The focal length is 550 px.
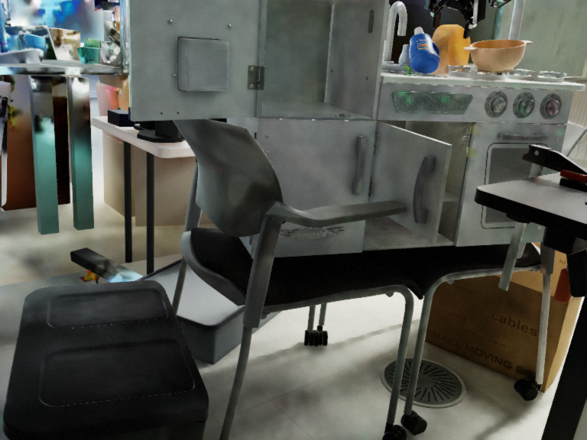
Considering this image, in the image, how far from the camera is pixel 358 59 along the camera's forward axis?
1204mm

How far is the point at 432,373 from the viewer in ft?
5.554

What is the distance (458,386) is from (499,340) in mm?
196

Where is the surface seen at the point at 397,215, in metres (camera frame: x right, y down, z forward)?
(0.207, -0.010, 1.102)

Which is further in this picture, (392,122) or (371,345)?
(371,345)

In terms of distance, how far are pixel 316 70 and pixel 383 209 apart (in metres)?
0.491

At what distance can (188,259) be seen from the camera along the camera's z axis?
4.120ft

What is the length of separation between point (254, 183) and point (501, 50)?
2.052ft

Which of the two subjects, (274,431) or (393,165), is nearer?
(393,165)

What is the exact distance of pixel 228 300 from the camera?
1748 millimetres

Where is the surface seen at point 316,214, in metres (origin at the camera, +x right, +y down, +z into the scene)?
(0.042, -0.010, 1.004)

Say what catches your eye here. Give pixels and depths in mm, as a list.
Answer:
- black rectangular slab (76,334): 1202 mm
- cabinet door (402,175): 1076 mm
- blue detergent bottle (423,58): 1295 mm
- chair (249,204): 1070 mm
- orange bowl (510,53): 1210 mm

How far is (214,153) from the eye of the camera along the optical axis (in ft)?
3.503

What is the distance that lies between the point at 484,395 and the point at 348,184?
0.853 metres

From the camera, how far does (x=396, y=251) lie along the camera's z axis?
142.1 cm

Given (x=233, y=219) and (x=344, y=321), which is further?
(x=344, y=321)

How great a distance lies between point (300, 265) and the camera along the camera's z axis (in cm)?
129.1

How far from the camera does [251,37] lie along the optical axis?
1022 mm
